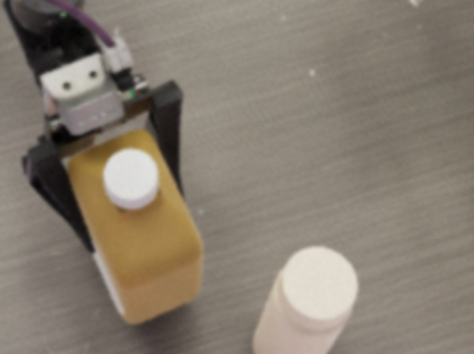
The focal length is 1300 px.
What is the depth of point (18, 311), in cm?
112.8
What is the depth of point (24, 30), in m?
1.024
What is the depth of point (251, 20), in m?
1.248
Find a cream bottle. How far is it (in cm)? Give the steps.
Pixel: (281, 337)
Endpoints: (261, 316), (328, 350)
Size in pixels = √((328 - 261)² + (350 - 316)²) = 75 px
True size ≈ 5.6 cm
Depth = focal length × true size / size in pixels = 1300 × 5.6 / 75 = 97.1 cm
